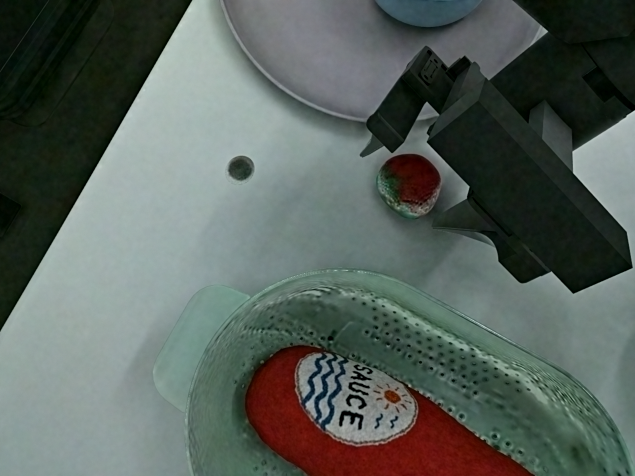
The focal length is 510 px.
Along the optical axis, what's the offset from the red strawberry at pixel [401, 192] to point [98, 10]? Looks like 59.4 centimeters.
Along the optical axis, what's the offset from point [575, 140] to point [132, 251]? Looks like 14.9 centimeters.
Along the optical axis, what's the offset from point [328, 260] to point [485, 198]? Looks like -19.2 centimeters.
